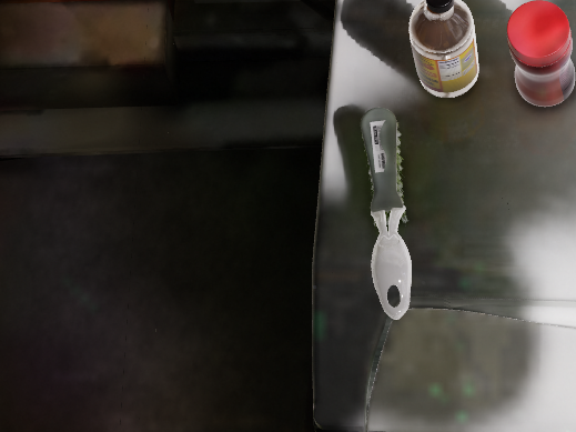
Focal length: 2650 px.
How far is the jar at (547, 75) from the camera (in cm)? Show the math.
Physical size ~ 6.4 cm
Endpoints: (515, 80), (574, 71)
Apparent size = sqrt((574 - 515)**2 + (80 - 71)**2) = 60 px
Depth = focal length * physical size / apparent size = 2650 * 6.4 / 60 = 282.7 cm
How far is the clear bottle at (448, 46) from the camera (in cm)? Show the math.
Physical size ~ 6.6 cm
Endpoints: (413, 51), (475, 44)
Apparent size = sqrt((475 - 413)**2 + (51 - 44)**2) = 62 px
Depth = focal length * physical size / apparent size = 2650 * 6.6 / 62 = 282.1 cm
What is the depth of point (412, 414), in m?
2.738
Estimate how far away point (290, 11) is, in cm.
378.2
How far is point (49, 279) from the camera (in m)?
3.751
